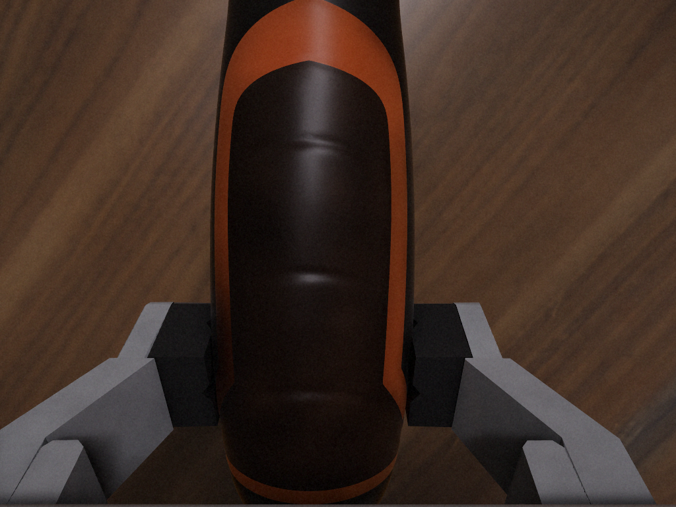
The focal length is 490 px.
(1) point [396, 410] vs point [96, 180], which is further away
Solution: point [96, 180]
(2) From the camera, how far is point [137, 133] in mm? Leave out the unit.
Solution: 194
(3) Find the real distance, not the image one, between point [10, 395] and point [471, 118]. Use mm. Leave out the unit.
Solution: 229
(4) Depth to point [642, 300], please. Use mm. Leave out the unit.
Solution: 210
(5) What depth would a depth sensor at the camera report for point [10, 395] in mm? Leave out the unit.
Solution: 217
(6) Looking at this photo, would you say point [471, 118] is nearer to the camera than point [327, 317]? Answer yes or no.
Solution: no
